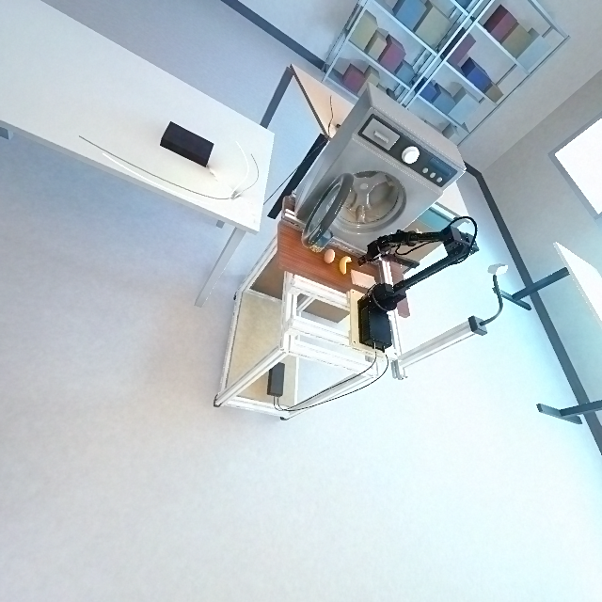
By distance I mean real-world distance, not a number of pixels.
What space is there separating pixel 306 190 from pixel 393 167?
12.21 inches

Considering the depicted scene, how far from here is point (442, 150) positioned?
1011mm

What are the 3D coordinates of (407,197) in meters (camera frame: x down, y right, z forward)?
(-0.353, 0.362, 1.117)

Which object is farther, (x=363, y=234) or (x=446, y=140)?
(x=363, y=234)

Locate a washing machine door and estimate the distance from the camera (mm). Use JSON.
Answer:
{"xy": [315, 229], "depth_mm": 927}

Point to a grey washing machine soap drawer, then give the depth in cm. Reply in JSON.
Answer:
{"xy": [388, 140], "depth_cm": 95.9}

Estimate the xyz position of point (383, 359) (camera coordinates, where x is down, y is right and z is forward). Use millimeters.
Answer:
(199, 279, 1117)

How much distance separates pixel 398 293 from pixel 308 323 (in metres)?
0.298

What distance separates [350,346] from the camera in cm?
106.6

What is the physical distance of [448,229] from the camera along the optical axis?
0.840 meters

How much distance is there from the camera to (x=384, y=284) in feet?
3.339

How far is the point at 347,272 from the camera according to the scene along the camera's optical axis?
4.173 ft

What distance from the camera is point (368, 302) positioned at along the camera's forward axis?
42.24 inches

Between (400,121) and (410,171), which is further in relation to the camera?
(410,171)

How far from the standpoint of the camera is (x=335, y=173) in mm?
1054

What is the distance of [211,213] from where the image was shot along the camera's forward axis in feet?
3.822

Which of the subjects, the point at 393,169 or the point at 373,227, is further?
the point at 373,227

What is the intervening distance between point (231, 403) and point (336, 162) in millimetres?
1042

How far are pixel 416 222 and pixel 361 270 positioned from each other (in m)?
0.368
